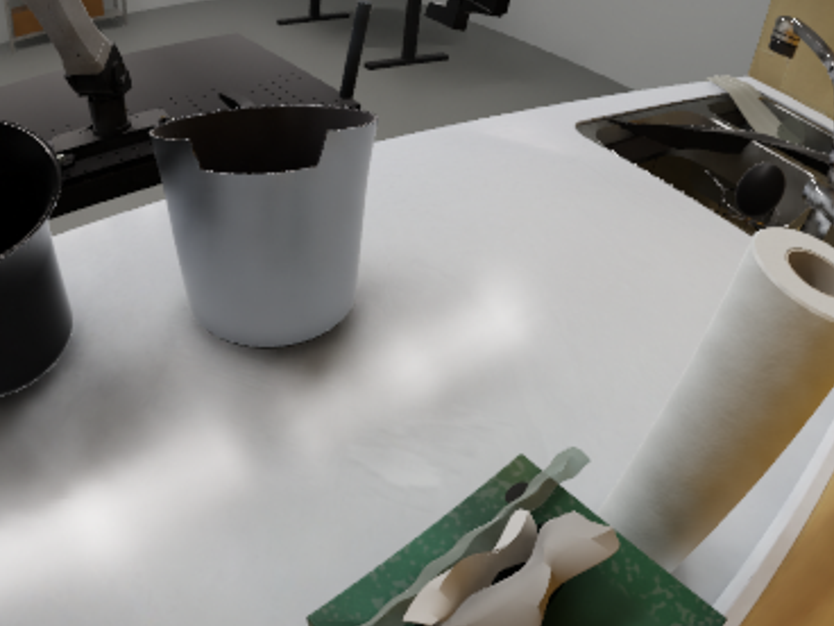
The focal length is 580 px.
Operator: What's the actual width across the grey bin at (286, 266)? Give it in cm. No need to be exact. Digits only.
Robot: 14
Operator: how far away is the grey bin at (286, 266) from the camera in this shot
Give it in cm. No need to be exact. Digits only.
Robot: 38
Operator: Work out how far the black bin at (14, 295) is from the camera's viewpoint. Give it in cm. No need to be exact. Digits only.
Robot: 32
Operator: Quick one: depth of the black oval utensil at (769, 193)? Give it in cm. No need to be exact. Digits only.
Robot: 73
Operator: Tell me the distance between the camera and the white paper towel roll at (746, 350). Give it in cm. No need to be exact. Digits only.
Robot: 20
